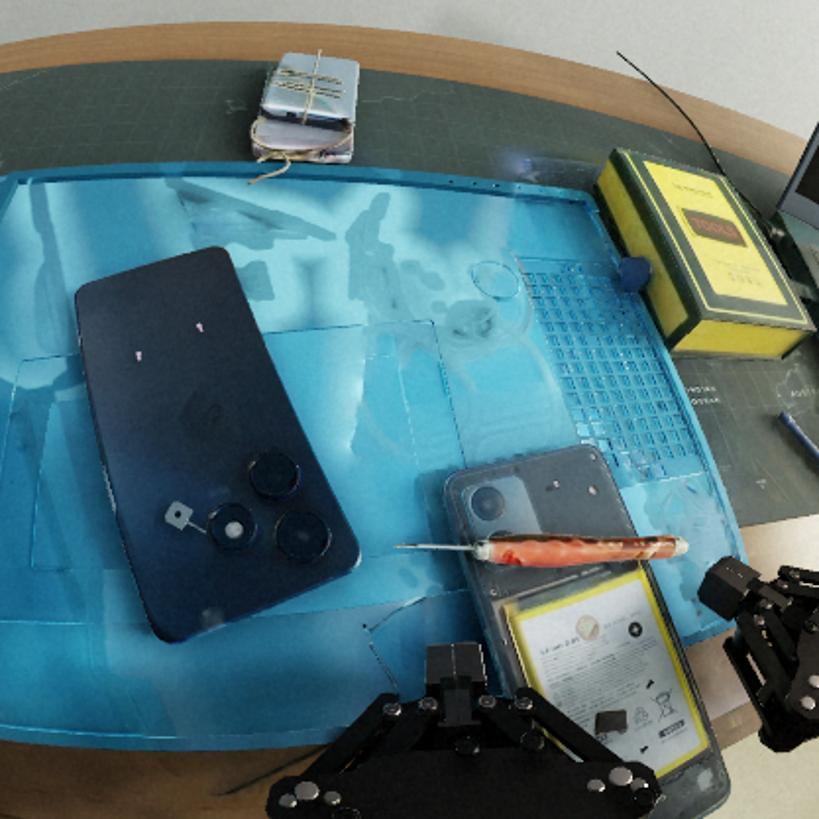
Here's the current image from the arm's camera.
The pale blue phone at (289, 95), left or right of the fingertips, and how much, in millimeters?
Left by 95 millimeters
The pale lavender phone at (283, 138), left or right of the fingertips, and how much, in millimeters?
Left by 92 millimeters
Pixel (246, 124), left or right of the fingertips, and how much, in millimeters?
Left by 124 millimeters
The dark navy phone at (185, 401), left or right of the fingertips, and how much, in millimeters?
Left by 102 millimeters
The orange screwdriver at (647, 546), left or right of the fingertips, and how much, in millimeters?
Right by 79 millimeters
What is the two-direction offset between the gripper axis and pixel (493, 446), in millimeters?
Right by 21 millimeters and up by 42 millimeters
